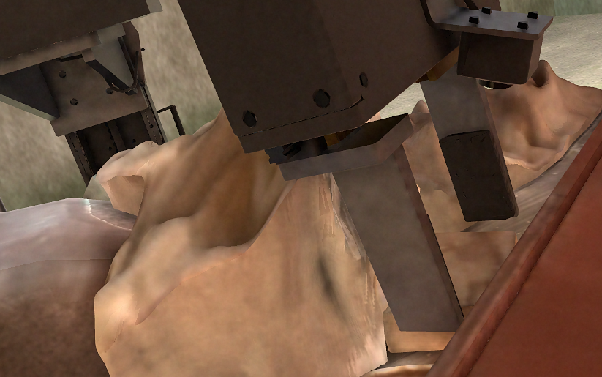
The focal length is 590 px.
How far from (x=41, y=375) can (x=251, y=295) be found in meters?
0.111

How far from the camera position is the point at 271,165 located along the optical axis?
227 millimetres

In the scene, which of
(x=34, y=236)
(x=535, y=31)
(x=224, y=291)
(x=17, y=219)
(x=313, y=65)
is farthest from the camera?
(x=17, y=219)

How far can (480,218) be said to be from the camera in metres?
0.285

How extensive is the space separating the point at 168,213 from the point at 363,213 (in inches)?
3.69

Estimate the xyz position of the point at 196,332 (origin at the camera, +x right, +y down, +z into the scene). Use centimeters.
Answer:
(-3.8, 5.3, 21.7)

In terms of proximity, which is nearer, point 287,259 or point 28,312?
point 287,259

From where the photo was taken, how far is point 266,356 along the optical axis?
0.721 ft

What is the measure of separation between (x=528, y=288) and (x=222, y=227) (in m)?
0.111

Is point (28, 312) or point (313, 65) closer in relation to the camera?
point (313, 65)

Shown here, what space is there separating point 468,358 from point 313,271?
74 millimetres

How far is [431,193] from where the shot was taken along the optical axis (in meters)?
0.321

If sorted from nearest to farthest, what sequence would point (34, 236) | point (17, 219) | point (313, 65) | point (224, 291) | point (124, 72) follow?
point (313, 65)
point (224, 291)
point (34, 236)
point (17, 219)
point (124, 72)

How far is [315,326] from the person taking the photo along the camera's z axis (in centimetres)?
22.7

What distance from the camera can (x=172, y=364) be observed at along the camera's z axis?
223mm

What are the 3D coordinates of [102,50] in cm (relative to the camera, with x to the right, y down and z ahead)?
(-24.1, -16.8, 71.3)

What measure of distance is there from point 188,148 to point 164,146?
0.044 feet

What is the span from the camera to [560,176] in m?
0.356

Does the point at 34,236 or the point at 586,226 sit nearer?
the point at 586,226

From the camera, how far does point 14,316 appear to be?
0.244 meters

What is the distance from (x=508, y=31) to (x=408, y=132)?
0.047m

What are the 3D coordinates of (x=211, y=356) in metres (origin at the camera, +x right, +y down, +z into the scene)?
(-0.034, 0.063, 0.225)

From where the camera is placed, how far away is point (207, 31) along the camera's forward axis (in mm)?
170
